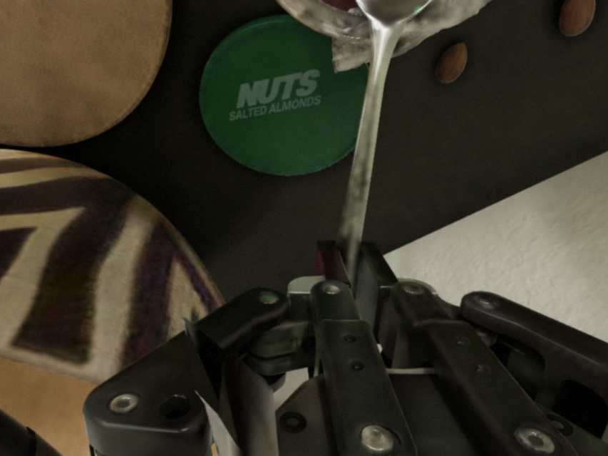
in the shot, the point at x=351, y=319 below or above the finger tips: below
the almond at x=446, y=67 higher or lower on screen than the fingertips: higher
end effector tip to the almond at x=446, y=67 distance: 110 millimeters
